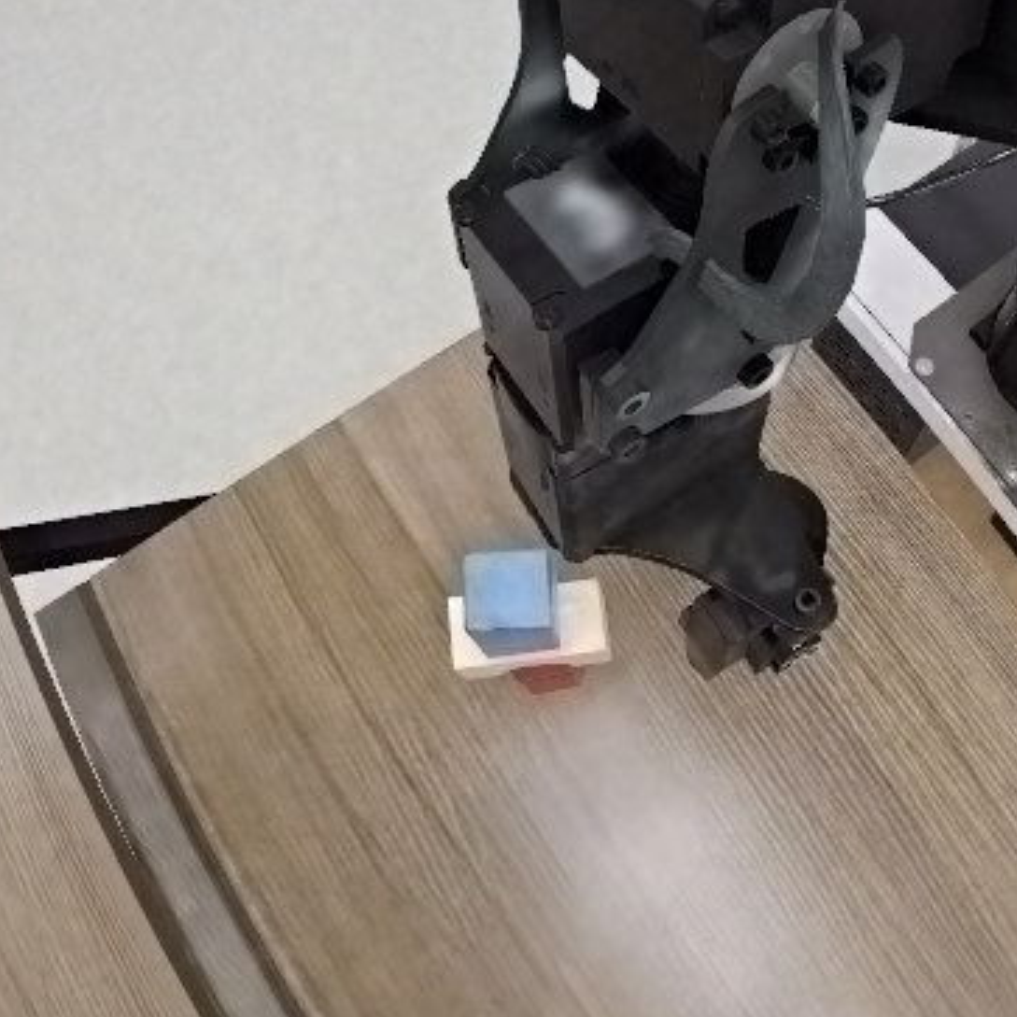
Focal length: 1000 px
1. the blue cube near <516, 592> how wide
[1] 76 millimetres [2] 32 millimetres [3] 50 millimetres [4] 117 millimetres
2
2. the depth at the blue cube near <516, 592>?
[1] 335 millimetres [2] 699 millimetres [3] 1460 millimetres [4] 3048 millimetres
1
